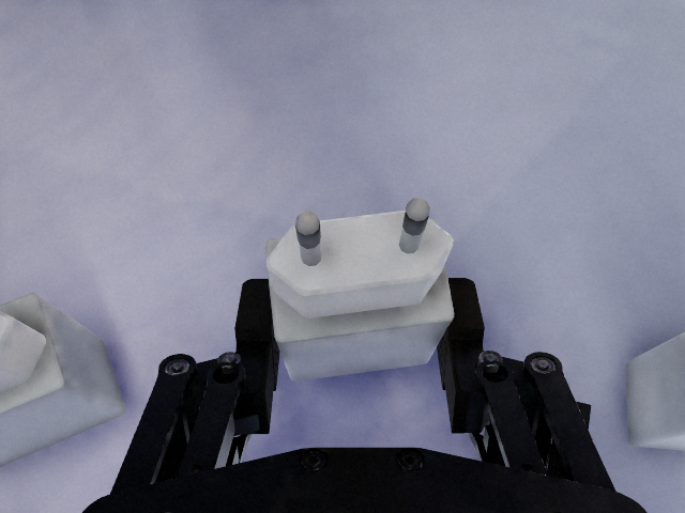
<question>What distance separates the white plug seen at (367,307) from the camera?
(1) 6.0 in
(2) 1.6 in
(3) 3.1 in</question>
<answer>1</answer>
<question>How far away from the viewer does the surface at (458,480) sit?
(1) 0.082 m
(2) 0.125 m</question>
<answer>2</answer>
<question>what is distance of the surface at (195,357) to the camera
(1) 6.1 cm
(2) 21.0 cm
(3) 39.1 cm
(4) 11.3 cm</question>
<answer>2</answer>
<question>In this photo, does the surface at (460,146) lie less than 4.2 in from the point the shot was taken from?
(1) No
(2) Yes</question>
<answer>1</answer>
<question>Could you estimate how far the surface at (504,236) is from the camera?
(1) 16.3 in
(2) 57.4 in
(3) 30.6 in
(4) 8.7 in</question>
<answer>4</answer>
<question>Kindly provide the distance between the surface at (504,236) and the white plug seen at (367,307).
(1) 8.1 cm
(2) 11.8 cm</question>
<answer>1</answer>
